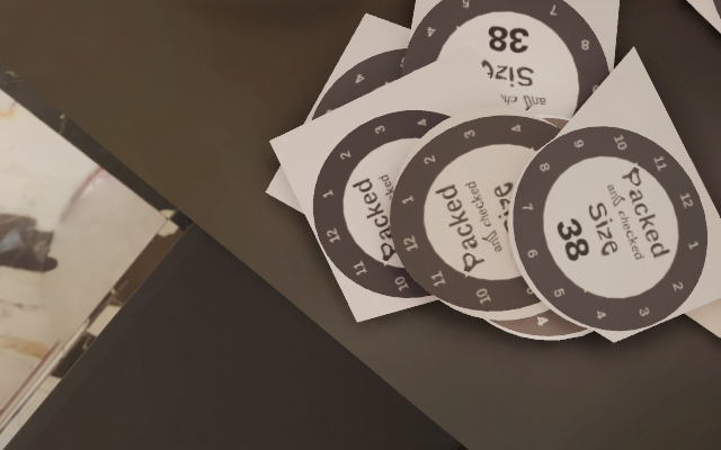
The distance from the camera to pixel (x=341, y=35) is 14.0 centimeters.
The z-distance from the camera to the round logo sticker near (x=425, y=226) is 12.3 centimeters.
The camera sees pixel (x=559, y=434) at a depth of 12.3 centimeters.
The round logo sticker near (x=425, y=226) and pixel (x=559, y=434) are 5.8 centimeters apart.
Taking depth into account, pixel (x=425, y=305) and pixel (x=114, y=107) are 9.5 centimeters apart.
From the lens, pixel (x=425, y=305) is about 12.8 centimeters away.
In the real scene, pixel (x=341, y=35) and pixel (x=454, y=264) are separated by 6.8 centimeters, point to point.
